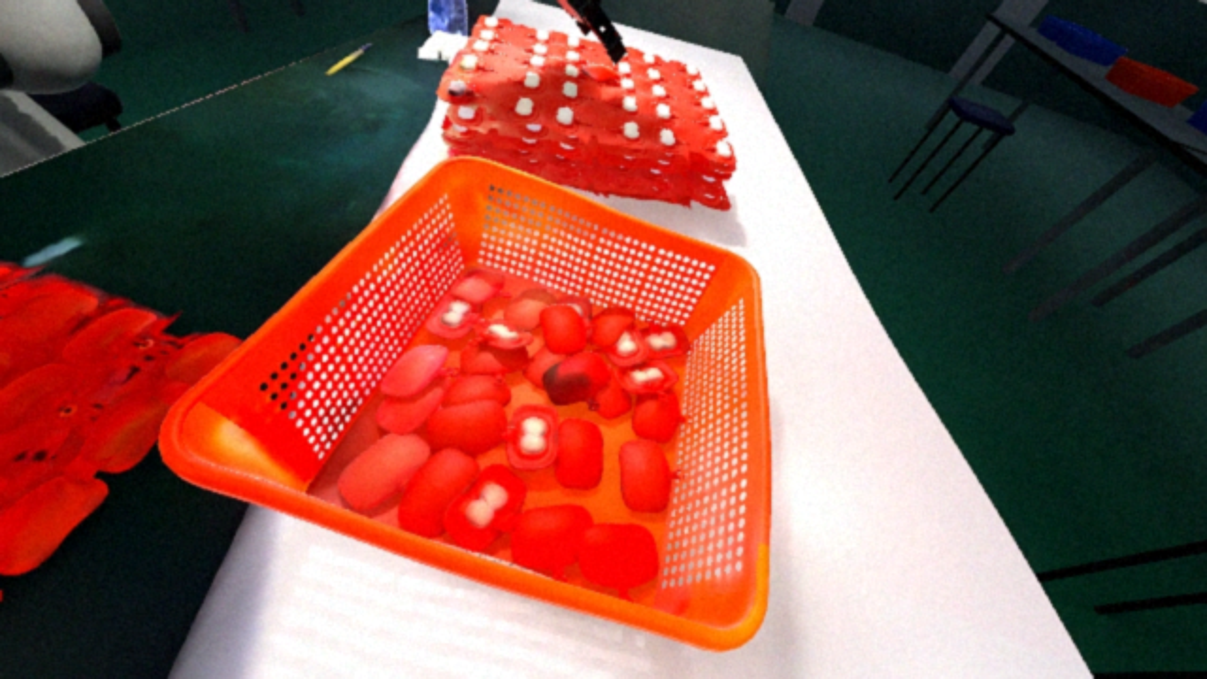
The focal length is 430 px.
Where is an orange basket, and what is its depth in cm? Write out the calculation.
Position in the image: (283, 455)
Opposite edges: (287, 303), (771, 471)
Size in the image = √((771 - 287)² + (471 - 303)²) = 512 px
True size ≈ 27.6 cm
Depth = focal length × true size / size in the image = 430 × 27.6 / 512 = 23.2 cm
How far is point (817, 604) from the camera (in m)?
0.286
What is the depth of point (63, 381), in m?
0.283
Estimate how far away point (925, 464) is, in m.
0.379
